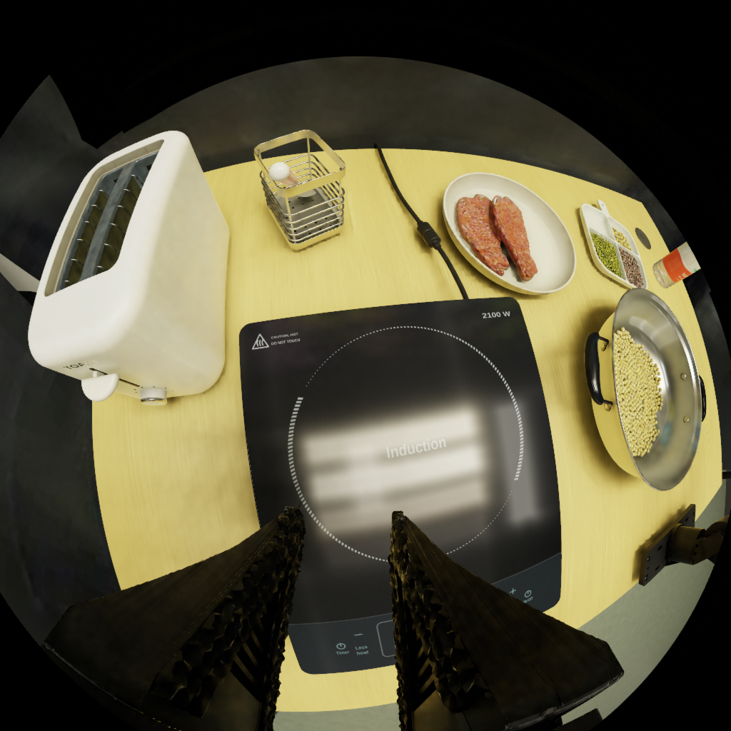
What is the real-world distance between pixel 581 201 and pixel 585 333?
319mm

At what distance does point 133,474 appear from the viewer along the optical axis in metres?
0.248

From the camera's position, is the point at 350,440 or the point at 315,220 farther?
the point at 315,220

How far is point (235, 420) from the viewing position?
0.276 metres

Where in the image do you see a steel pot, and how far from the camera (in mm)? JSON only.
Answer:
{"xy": [647, 322], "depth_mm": 316}

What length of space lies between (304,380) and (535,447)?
0.718 feet

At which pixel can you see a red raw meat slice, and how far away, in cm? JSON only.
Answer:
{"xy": [481, 224], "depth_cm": 34.4}

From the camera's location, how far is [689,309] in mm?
400

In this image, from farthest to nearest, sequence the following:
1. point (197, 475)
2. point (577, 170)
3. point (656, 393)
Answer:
point (577, 170) > point (656, 393) > point (197, 475)

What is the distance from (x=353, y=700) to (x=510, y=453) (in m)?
0.367

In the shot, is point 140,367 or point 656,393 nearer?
point 140,367

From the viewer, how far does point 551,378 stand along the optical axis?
31.5 centimetres

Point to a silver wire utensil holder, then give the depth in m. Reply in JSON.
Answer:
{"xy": [285, 208], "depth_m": 0.334}

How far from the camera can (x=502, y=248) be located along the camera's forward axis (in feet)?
1.153

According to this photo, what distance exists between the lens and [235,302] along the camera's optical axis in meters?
0.307

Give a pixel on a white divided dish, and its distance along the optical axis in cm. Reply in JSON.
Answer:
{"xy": [609, 245], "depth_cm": 37.7}

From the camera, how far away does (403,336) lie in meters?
0.256

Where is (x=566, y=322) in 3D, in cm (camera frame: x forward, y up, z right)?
(33.8, 5.9, 27.4)

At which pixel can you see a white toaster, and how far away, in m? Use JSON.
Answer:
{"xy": [106, 328], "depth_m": 0.124}

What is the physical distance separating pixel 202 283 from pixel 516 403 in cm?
30.7

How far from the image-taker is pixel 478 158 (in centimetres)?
41.0

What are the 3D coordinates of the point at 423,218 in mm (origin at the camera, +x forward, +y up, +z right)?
(356, 195, 77)
